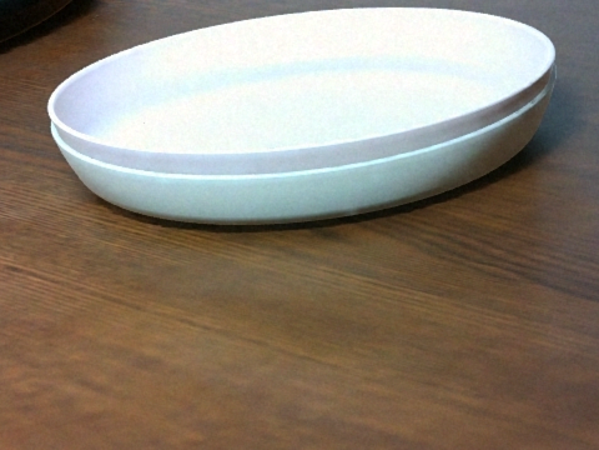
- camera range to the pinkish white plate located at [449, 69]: 0.97 m
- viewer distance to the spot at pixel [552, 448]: 0.67 m
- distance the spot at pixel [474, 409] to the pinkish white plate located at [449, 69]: 0.29 m
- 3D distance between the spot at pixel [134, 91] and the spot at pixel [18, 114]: 0.07 m
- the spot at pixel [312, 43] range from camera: 1.00 m
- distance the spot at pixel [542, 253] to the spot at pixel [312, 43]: 0.22 m
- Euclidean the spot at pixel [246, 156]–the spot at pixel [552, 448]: 0.20 m
